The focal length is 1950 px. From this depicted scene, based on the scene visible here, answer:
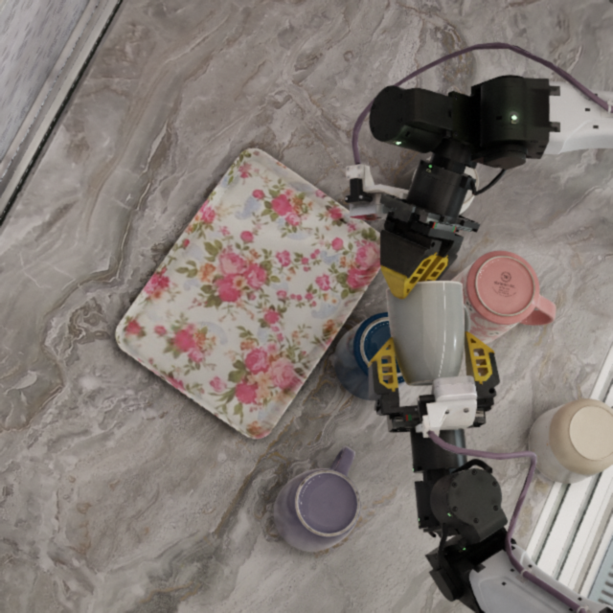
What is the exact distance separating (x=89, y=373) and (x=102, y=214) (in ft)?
0.611

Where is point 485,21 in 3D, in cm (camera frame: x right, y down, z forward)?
(21.9, -35.0, 239.7)

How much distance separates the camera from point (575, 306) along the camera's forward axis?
233.6cm

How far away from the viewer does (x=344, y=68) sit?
2342mm

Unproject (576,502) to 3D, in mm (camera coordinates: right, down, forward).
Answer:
(315, 229, 2281)

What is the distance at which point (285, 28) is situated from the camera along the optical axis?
2.338 meters

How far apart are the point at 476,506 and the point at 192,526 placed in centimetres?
38.4

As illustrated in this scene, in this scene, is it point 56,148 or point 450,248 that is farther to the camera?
point 56,148

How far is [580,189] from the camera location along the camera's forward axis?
237.3 centimetres

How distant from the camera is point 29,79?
2.106 m

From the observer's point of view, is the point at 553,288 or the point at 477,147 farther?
the point at 553,288

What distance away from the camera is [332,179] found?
2306mm

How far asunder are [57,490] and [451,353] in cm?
46.8

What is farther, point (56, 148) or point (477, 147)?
point (56, 148)

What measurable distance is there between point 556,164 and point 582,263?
0.127 m

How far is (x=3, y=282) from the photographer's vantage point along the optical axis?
2.192m

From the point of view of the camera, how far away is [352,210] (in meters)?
2.064
